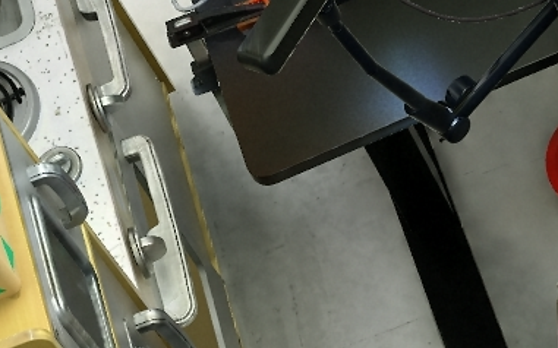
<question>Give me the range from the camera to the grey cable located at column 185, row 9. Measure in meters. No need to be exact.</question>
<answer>3.5 m</answer>
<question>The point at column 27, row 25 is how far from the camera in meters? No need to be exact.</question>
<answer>3.7 m</answer>
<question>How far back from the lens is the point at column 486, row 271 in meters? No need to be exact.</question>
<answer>4.1 m</answer>
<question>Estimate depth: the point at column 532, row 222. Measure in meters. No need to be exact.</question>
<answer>4.1 m</answer>
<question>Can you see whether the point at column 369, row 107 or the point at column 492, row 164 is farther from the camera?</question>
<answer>the point at column 492, row 164</answer>
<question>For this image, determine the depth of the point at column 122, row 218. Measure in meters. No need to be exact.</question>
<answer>3.6 m</answer>
